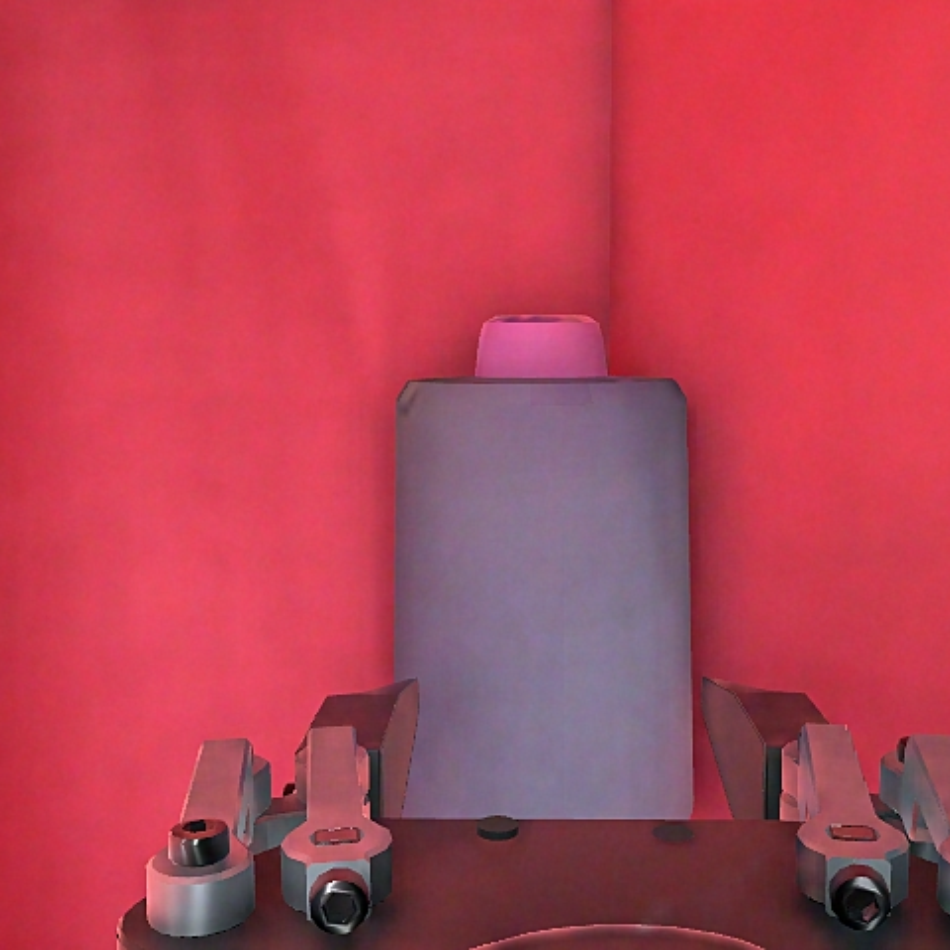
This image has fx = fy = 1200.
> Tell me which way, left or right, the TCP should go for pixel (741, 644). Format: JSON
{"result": "right"}
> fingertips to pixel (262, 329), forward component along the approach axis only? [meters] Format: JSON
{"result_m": 0.034}
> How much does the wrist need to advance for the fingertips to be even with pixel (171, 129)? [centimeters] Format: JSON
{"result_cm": 2.7}
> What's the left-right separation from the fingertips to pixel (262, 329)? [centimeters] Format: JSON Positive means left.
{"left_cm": 6.3}
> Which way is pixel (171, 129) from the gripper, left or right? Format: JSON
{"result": "left"}
